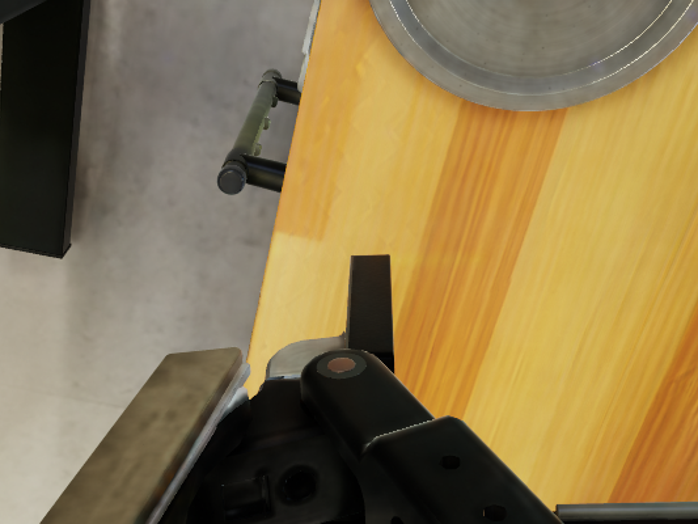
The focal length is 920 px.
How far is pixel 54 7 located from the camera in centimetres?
77.8

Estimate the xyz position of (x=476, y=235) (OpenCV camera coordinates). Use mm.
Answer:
(40, -8, 286)

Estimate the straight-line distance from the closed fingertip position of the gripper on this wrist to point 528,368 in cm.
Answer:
13.8

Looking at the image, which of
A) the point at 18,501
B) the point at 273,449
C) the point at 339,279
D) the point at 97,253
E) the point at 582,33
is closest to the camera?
the point at 273,449

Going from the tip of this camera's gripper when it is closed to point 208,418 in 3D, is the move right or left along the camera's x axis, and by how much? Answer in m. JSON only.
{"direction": "left", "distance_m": 0.054}

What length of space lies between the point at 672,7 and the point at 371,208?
102 mm

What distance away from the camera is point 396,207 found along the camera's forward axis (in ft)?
0.93

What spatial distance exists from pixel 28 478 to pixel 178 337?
26.5 centimetres

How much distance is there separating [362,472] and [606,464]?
237mm

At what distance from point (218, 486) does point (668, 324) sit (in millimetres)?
216

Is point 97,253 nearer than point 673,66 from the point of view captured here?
No

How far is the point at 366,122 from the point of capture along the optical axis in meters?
0.27

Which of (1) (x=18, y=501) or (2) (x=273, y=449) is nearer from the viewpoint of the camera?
(2) (x=273, y=449)

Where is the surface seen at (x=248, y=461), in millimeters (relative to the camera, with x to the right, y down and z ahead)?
(-13, 26, 118)

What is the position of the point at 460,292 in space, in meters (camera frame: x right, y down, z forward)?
(0.036, 0.010, 0.294)

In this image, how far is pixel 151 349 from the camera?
96.6cm

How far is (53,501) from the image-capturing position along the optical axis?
3.454 feet

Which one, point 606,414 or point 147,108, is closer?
point 606,414

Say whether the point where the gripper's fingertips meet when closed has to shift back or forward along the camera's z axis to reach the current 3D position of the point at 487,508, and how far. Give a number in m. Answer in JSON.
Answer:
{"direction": "back", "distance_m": 0.082}

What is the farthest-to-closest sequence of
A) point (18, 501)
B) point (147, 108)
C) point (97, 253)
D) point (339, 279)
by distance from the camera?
point (18, 501), point (97, 253), point (147, 108), point (339, 279)

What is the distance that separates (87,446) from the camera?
1020 millimetres

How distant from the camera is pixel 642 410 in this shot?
31.1 centimetres

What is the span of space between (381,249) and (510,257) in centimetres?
4.0

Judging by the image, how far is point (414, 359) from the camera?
30.5 cm

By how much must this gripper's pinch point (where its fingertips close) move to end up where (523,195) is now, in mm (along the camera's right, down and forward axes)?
(17, -24, 107)

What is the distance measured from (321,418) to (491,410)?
0.669 ft

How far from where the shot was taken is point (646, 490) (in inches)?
12.81
